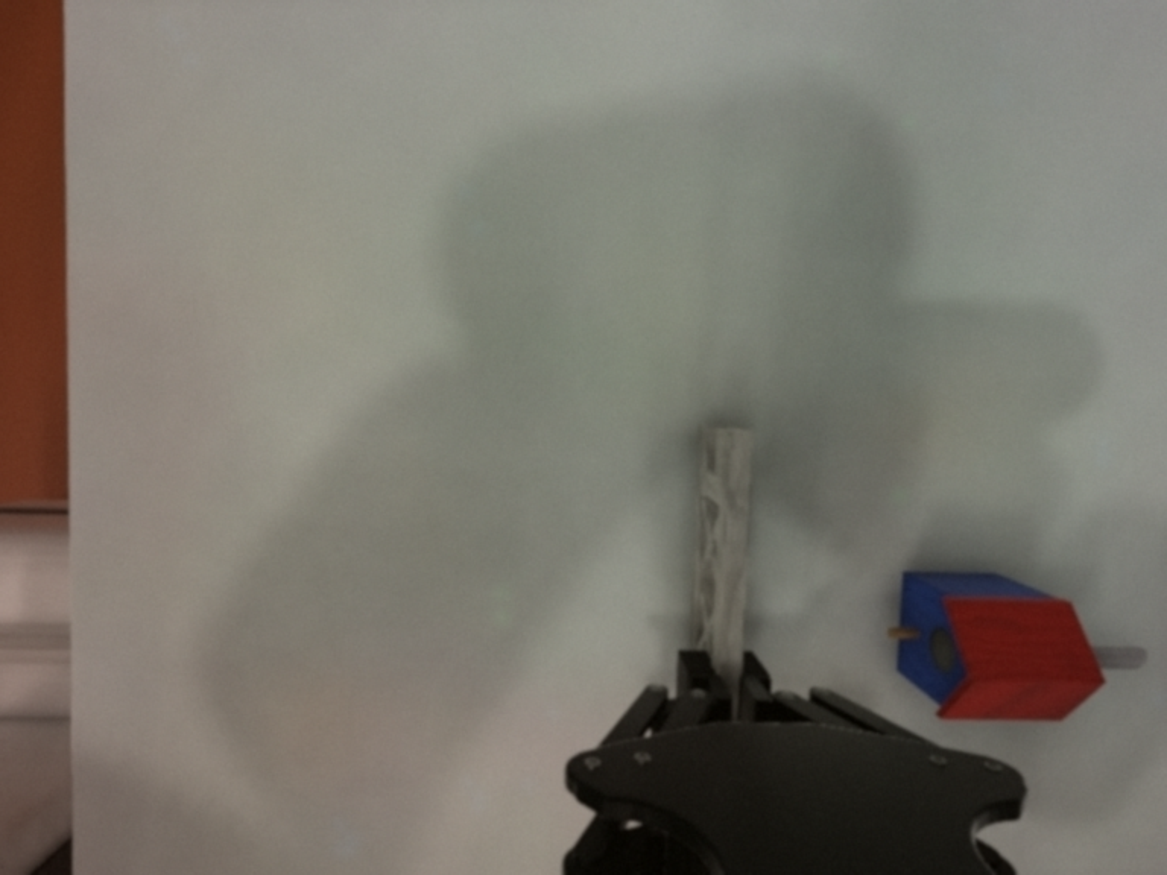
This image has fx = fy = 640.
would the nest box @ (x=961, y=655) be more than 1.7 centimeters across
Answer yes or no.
Yes.
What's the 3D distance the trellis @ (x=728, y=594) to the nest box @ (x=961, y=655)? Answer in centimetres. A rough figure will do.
7
